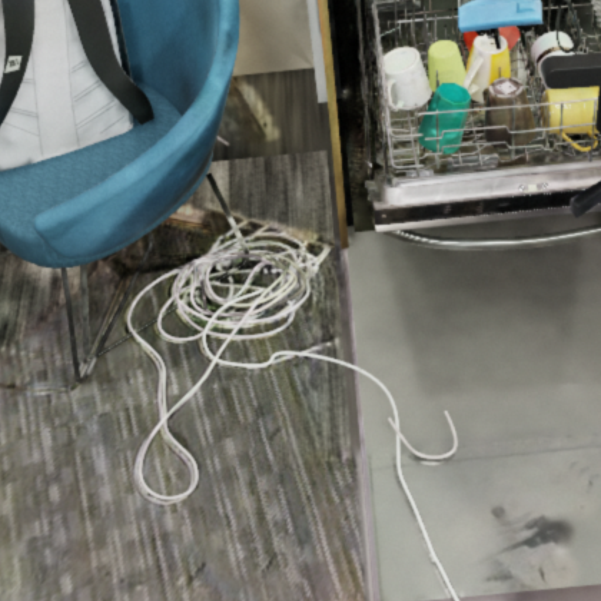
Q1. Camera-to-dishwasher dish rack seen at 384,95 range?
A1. 2.26 m.

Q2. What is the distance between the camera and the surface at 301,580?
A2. Maybe 2.37 m.

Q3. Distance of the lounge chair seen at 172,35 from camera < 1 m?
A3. no

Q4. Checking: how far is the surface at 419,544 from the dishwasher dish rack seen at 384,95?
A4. 0.88 m

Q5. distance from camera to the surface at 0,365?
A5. 2.83 m.

